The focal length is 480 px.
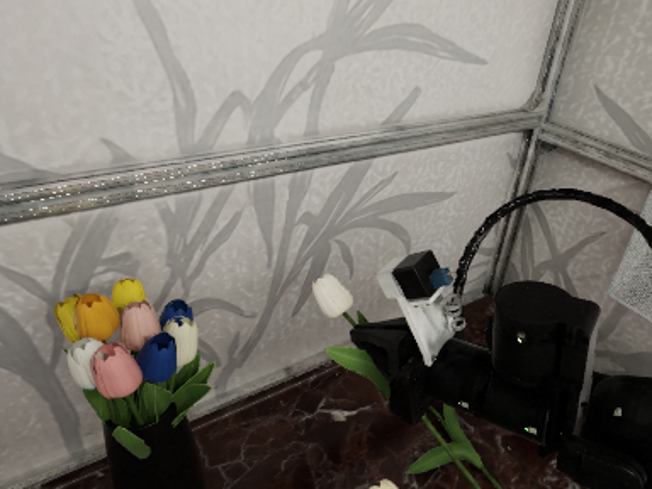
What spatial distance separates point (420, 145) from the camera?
70.0 cm

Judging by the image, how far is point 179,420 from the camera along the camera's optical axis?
1.626 ft

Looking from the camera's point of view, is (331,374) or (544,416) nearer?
(544,416)

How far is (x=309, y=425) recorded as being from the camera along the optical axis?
72.4cm

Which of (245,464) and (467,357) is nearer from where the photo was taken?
(467,357)

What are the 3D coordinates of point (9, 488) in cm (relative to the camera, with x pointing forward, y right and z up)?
(66.4, -40.9, -31.7)

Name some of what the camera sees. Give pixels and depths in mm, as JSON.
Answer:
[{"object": "blue tulip", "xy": [160, 345], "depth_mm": 452}, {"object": "pink tulip", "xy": [112, 370], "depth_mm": 401}, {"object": "white tulip", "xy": [335, 299], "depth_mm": 487}]

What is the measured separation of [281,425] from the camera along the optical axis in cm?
72.4

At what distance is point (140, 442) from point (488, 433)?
0.503 meters

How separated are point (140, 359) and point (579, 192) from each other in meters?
0.395

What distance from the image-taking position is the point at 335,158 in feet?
2.087

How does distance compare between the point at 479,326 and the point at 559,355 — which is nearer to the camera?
the point at 559,355

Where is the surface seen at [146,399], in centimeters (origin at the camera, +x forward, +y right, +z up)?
(46.4, -16.5, -14.4)

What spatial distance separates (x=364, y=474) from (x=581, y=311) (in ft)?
1.462

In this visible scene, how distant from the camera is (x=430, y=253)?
0.395 meters

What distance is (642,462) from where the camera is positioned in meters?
0.310

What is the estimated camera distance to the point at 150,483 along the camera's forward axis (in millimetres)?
505

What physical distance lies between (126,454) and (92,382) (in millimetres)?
106
